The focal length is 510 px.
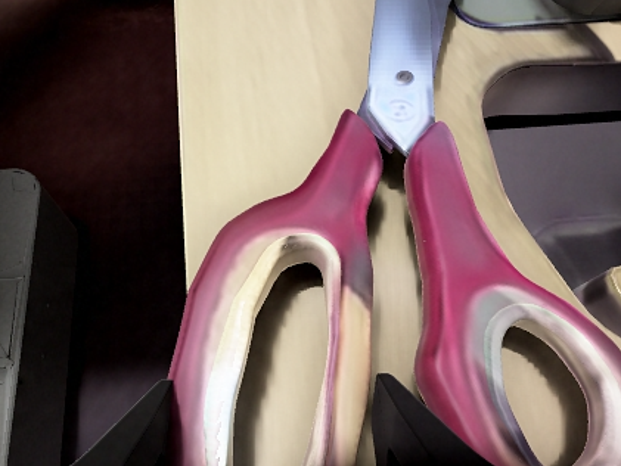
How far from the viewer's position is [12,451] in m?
0.636

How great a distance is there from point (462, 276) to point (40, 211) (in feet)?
2.616

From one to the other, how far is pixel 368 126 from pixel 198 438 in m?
0.088

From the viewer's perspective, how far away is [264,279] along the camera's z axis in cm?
11.8

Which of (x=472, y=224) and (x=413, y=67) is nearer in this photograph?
(x=472, y=224)

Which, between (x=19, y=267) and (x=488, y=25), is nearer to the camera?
(x=488, y=25)

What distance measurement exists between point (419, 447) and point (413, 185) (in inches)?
2.72

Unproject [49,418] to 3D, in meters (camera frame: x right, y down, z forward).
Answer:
(-0.399, 0.283, 0.758)

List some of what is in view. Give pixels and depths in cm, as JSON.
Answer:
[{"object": "pink handled scissors", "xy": [458, 294], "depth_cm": 11.9}]

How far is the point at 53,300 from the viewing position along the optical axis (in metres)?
0.804

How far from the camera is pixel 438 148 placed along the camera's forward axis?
5.32 inches

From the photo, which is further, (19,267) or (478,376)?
(19,267)

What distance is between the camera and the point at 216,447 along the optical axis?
0.333 ft

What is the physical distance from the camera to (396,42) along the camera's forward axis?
6.06 inches

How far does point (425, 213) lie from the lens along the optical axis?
12.8cm

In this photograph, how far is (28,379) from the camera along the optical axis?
69.5 centimetres

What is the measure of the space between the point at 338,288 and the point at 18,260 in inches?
29.62

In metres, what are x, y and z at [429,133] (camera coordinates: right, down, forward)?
(0.031, -0.026, 0.137)
